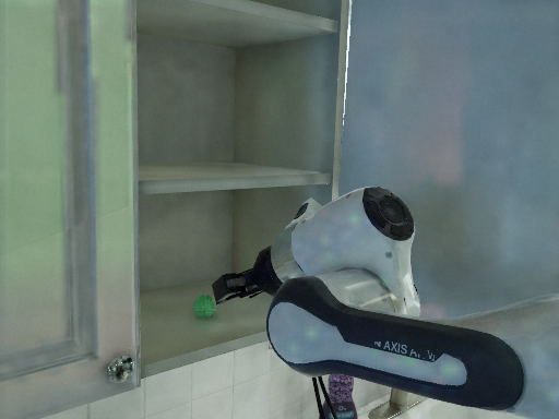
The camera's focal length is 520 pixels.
The green spiky ball near (203, 308) lies at roughly 88.5 cm from the camera.
The estimated depth of the spot at pixel (494, 96) from the camera is 66.1 cm.
From the viewpoint of this photo, the spot at pixel (175, 32) is 90.9 cm away.
Between the spot at pixel (456, 107) and the spot at pixel (316, 11), the one more in the foreground is the spot at pixel (456, 107).
The spot at pixel (456, 43) has a depth from the camera of 69.7 cm.
In this image, the depth of the spot at pixel (92, 37) is roughly 57.9 cm.
